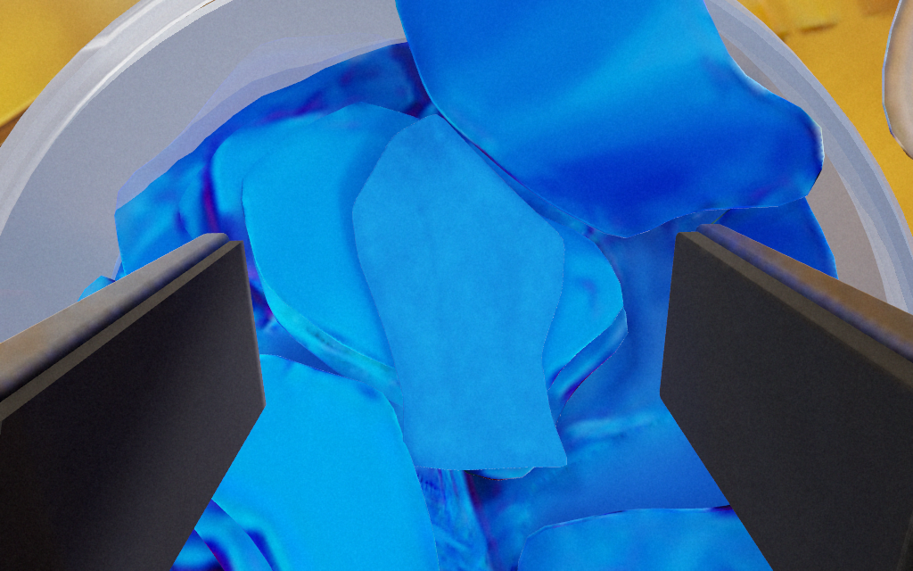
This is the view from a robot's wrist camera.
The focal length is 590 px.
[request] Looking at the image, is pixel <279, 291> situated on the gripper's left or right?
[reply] Left
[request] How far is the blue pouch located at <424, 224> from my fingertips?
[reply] About 79 mm
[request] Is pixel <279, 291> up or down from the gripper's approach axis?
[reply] Down
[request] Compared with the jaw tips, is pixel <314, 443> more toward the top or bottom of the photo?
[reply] Bottom
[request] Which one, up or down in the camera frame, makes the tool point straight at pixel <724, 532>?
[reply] Down
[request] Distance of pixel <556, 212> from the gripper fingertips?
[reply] About 106 mm
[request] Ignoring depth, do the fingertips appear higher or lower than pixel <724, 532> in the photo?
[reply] Higher
